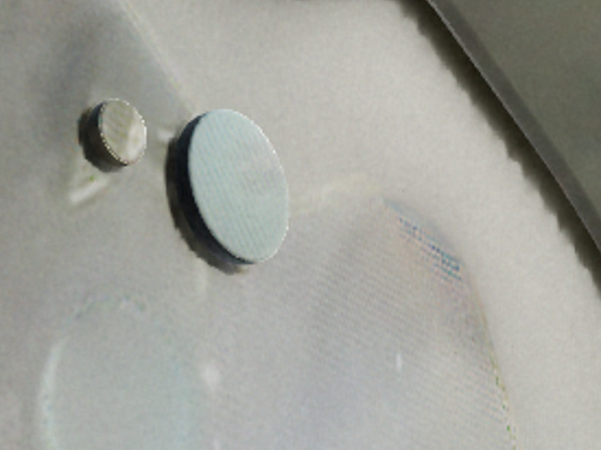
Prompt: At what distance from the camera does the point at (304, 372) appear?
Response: 16.7 centimetres

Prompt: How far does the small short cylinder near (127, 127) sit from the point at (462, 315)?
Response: 8.3 centimetres

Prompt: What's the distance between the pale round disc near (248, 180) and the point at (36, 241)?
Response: 3.7 centimetres

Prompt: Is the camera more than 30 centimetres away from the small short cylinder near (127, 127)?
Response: no

